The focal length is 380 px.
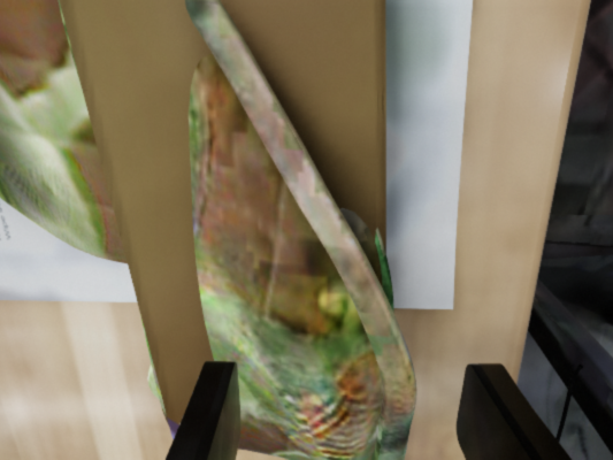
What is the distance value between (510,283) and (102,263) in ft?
0.55

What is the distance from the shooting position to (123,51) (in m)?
0.09

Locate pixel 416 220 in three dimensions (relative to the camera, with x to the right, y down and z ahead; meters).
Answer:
(0.040, -0.004, 0.140)

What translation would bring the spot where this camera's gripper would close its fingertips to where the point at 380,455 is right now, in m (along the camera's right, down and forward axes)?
(0.011, 0.028, 0.020)

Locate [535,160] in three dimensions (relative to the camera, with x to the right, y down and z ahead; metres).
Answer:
(0.077, -0.024, 0.130)

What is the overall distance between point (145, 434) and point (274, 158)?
0.18 metres

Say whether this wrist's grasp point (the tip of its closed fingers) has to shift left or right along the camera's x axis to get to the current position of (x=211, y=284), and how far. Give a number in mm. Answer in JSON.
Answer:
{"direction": "left", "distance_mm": 36}

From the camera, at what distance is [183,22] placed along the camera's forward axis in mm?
86

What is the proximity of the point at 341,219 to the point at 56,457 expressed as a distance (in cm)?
23.6

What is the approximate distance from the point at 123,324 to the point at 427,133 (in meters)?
0.16

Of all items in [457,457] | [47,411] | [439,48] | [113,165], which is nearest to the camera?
[113,165]

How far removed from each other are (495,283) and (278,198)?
0.322 ft

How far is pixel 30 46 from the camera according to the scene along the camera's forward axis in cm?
10.7

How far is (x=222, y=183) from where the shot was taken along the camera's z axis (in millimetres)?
95

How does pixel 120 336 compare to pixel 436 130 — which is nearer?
pixel 436 130

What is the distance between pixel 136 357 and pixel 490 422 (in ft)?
0.54

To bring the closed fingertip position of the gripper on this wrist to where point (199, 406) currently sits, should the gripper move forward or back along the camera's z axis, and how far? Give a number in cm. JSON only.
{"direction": "back", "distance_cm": 2.0}

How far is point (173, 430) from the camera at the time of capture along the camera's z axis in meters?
0.12

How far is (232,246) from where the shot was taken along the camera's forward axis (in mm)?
99

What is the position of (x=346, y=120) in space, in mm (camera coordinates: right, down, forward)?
(11, -29, 102)

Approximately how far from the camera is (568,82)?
121 millimetres

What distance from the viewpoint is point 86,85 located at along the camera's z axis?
0.287ft

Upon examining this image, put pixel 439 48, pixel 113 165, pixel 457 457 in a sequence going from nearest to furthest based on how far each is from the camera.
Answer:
pixel 113 165, pixel 439 48, pixel 457 457

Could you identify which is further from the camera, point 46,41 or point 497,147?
point 497,147

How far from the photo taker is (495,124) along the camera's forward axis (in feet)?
0.42

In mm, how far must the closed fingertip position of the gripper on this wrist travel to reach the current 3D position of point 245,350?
33

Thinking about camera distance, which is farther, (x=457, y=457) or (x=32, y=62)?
(x=457, y=457)
